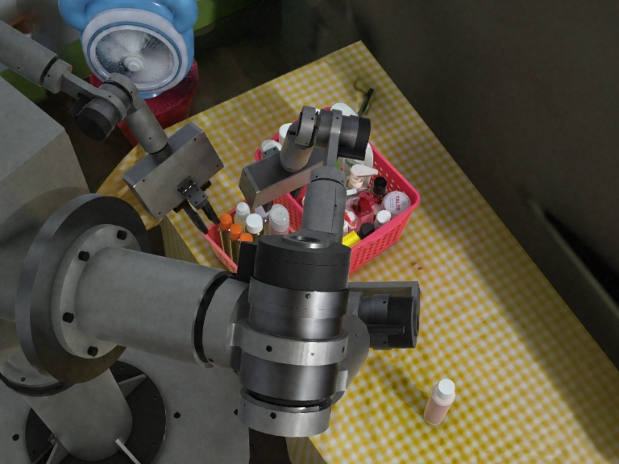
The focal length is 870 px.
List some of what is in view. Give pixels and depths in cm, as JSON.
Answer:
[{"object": "pale pink bottle", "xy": [437, 412], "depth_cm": 140.2}]

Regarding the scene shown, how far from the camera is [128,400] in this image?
5.223 feet

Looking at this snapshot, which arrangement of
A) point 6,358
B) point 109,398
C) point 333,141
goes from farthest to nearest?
1. point 109,398
2. point 333,141
3. point 6,358

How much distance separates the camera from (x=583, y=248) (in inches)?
71.44

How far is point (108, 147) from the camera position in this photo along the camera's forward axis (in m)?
2.24

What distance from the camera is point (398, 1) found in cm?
206.6

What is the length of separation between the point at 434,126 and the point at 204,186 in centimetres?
91.9

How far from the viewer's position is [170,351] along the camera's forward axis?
27.64 inches

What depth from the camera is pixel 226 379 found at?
5.334ft

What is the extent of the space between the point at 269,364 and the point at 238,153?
3.627ft

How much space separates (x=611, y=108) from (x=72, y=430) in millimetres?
1059

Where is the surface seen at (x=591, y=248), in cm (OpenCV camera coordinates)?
(57.8, 3.4, 178.7)

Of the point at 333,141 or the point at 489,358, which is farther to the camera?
the point at 489,358

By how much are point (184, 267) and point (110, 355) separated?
0.15 meters

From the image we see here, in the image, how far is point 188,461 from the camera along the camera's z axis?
5.085 feet

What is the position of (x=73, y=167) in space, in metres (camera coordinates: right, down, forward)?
(-0.210, -0.058, 0.777)

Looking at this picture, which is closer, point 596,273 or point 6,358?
point 6,358

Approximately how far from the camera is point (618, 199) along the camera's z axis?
1632 millimetres
